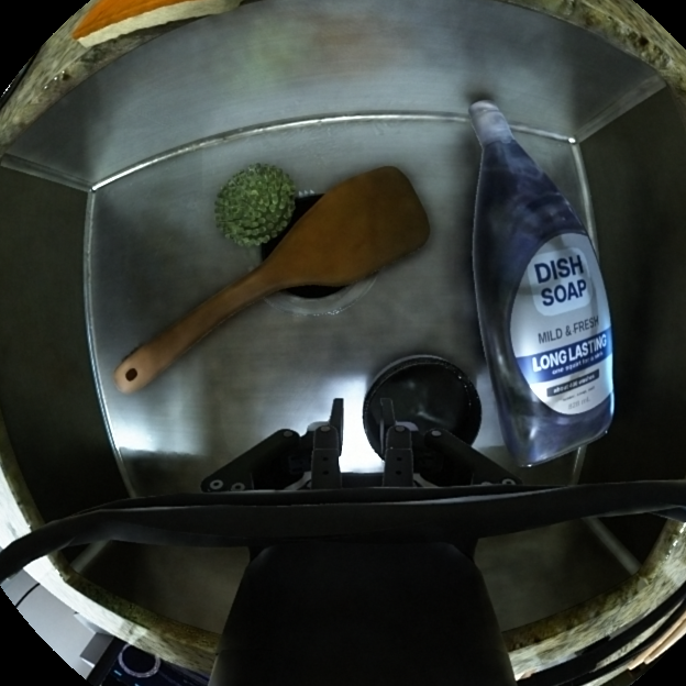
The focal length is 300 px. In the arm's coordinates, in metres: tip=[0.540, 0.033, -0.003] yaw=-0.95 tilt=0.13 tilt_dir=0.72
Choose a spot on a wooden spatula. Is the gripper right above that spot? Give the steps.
Wooden spatula: at (364, 224)
Spot straight below the gripper: (363, 389)
Offset right in the image ≈ 0.001 m
Offset up in the image ≈ 0.131 m
Image right, in the arm's axes = (cos(yaw), sin(yaw)) = (cos(-0.95), sin(-0.95)) = (0.582, -0.813)
Image up, in the arm's axes = (-sin(yaw), cos(yaw)) = (0.813, 0.582)
Move = offset right × image right + offset up × image up = 0.001 × (0.582, -0.813) + 0.131 × (0.813, 0.582) = (0.107, 0.075) m
Goal = tip + move = (0.540, 0.033) + (0.107, 0.075) = (0.647, 0.108) m
Length of the move = √(0.107² + 0.075²) = 0.131 m
Lined up (within 0.02 m)? 0.131 ≥ 0.02, so no
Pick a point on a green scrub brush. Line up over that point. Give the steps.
Green scrub brush: at (269, 198)
Spot straight below the gripper: (363, 389)
Offset right in the image ≈ -0.070 m
Offset up in the image ≈ 0.152 m
Image right, in the arm's axes = (cos(yaw), sin(yaw)) = (cos(-0.95), sin(-0.95)) = (0.582, -0.813)
Image up, in the arm's axes = (-sin(yaw), cos(yaw)) = (0.813, 0.582)
Move = offset right × image right + offset up × image up = -0.070 × (0.582, -0.813) + 0.152 × (0.813, 0.582) = (0.083, 0.145) m
Goal = tip + move = (0.540, 0.033) + (0.083, 0.145) = (0.623, 0.178) m
Length of the move = √(0.083² + 0.145²) = 0.167 m
Lined up before the move (within 0.02 m)? 0.167 ≥ 0.02, so no
